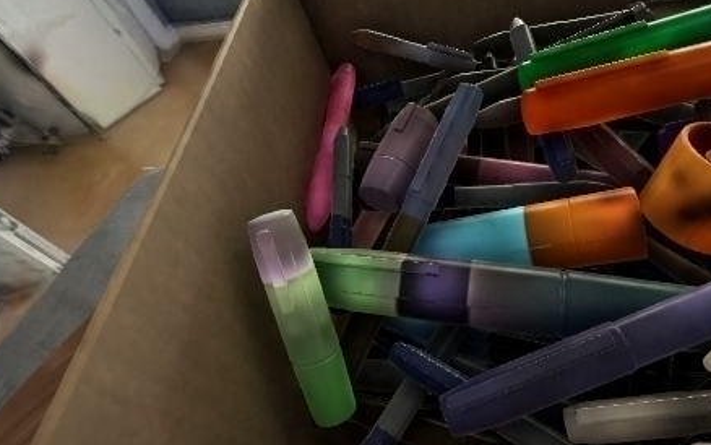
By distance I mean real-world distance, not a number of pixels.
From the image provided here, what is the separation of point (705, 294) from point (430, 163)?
0.07 meters

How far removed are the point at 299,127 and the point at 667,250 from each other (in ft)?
0.43

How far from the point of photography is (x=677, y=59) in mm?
117

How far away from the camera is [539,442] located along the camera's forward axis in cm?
9.4

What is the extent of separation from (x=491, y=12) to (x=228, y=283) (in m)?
0.16

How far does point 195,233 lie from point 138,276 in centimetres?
2.0

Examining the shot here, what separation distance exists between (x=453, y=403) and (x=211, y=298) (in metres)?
0.06

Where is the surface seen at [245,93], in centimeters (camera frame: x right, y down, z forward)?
(-3.2, -3.9, 14.4)

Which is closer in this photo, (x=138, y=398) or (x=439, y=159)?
(x=138, y=398)

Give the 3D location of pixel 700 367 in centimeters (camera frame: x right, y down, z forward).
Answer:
(10.2, 4.3, 12.9)

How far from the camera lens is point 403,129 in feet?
0.48

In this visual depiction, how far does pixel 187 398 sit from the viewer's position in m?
0.10

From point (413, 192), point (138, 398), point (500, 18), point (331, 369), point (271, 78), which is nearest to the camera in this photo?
point (138, 398)

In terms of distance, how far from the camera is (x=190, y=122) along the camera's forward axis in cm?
11.6

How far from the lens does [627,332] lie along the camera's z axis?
0.09 metres

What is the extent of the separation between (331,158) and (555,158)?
0.08 metres

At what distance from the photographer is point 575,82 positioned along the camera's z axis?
0.396 ft

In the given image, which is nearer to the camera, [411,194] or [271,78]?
[411,194]

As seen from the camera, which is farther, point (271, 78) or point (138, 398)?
point (271, 78)

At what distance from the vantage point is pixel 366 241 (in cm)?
16.7

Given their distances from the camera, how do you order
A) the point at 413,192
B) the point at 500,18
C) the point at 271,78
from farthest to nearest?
the point at 500,18, the point at 271,78, the point at 413,192

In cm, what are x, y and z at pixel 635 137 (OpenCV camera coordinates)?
(11.1, -3.4, 17.4)

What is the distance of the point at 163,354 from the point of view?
9.5 centimetres
